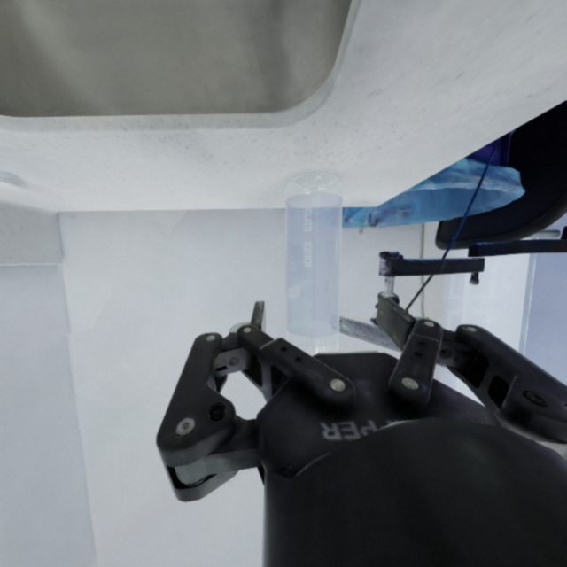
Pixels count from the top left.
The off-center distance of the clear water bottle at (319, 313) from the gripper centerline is 1.5 cm to the right.
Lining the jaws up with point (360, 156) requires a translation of 4.7 cm to the right and 11.7 cm up.
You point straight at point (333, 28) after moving 0.4 cm to the right and 18.0 cm up.
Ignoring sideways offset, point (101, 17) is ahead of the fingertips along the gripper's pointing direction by 6.5 cm.
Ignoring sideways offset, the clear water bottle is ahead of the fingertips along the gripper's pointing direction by 6.5 cm.
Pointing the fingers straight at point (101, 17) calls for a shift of 16.2 cm to the left and 20.4 cm up.
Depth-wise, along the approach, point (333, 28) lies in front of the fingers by 2.9 cm.
